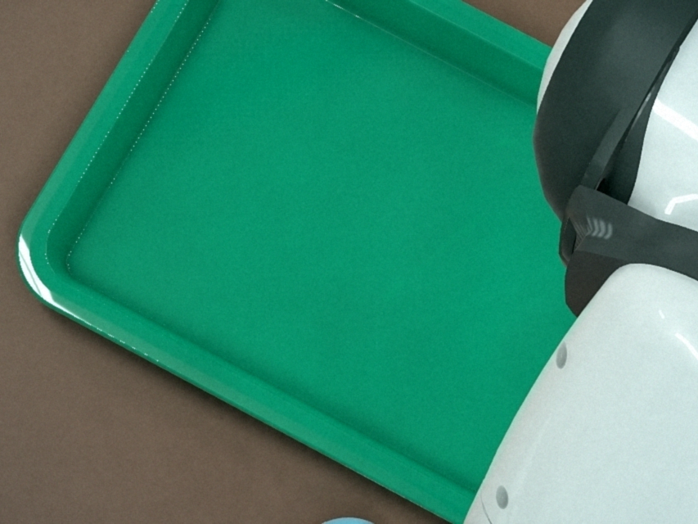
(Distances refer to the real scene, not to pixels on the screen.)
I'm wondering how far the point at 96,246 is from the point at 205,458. about 13 cm
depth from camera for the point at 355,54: about 142 cm
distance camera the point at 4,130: about 139 cm
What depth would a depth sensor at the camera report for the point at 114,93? about 137 cm
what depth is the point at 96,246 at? about 137 cm
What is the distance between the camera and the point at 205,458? about 135 cm
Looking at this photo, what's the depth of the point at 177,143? about 139 cm
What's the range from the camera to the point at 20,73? about 140 cm
